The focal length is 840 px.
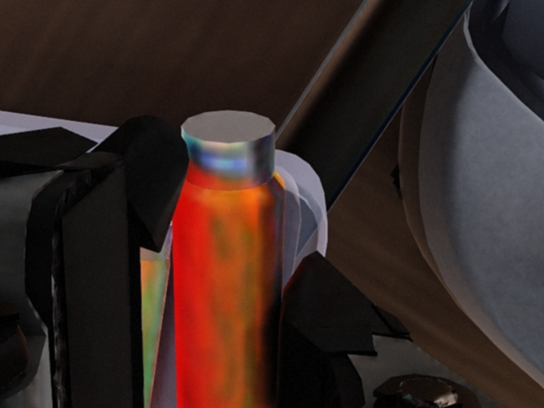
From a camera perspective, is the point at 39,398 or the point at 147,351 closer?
the point at 39,398

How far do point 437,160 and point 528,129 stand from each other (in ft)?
0.230

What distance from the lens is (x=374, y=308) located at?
106 millimetres

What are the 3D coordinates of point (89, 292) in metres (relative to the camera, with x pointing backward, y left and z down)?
(-0.088, 0.019, 0.009)

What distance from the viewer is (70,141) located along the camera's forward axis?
9.2 centimetres

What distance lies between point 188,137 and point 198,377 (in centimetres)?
3.5

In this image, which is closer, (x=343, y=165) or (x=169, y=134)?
(x=169, y=134)

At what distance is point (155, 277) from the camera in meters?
0.164

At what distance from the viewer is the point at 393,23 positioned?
21.3 centimetres

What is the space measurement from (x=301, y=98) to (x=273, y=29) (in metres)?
0.017

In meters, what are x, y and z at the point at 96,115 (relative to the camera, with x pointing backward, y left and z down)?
(-0.198, 0.042, -0.021)

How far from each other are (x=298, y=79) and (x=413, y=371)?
0.374 feet

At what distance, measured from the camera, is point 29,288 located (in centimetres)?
7.6

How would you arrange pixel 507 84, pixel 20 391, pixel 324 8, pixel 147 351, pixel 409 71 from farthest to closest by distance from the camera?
1. pixel 507 84
2. pixel 409 71
3. pixel 324 8
4. pixel 147 351
5. pixel 20 391

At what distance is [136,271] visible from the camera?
3.92 inches

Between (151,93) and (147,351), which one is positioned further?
(151,93)

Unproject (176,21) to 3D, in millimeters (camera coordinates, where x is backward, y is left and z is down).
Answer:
(-194, 22, -42)

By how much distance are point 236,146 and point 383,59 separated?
0.120 meters

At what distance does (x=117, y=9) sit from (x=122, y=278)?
4.46 inches

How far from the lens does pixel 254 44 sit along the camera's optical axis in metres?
0.195

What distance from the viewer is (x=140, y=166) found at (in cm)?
9.5

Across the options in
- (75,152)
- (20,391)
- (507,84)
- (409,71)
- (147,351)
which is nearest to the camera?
(20,391)

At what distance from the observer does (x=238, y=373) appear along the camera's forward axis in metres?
0.116
